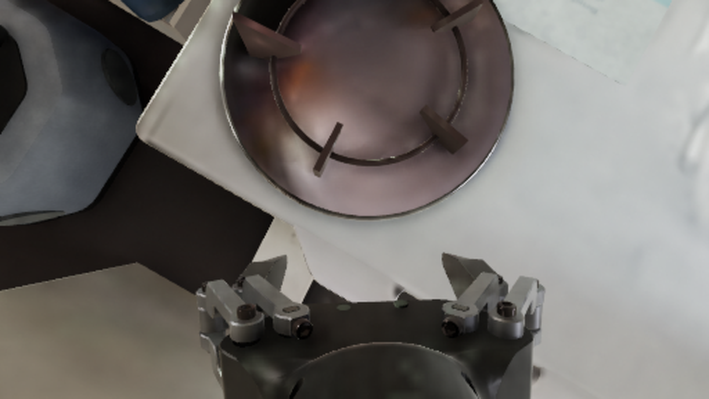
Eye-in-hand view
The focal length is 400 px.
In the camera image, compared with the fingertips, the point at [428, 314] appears lower.
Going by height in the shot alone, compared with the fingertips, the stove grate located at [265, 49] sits higher.
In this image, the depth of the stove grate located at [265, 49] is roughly 28.5cm.
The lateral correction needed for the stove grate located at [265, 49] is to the left.
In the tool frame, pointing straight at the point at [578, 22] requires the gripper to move up.
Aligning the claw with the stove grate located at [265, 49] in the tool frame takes 6.8cm to the left and 12.9cm up.
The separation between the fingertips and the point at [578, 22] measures 26.4cm.
